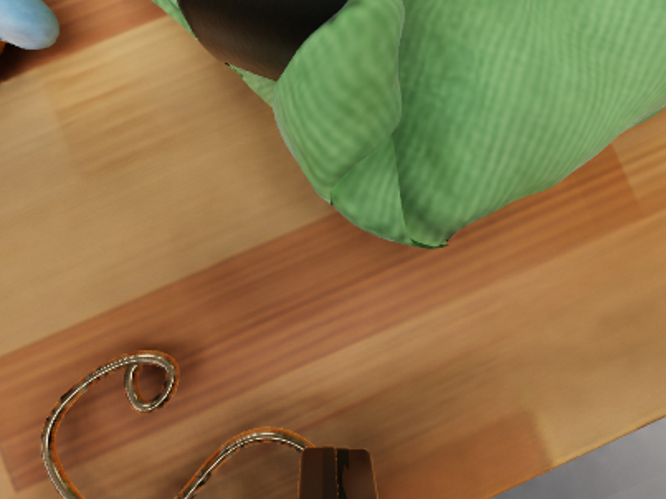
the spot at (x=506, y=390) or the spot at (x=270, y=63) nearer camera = The spot at (x=270, y=63).
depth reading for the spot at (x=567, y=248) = 4.4 in.
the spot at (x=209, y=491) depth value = 4.3 in.
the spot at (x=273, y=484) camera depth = 4.4 in.
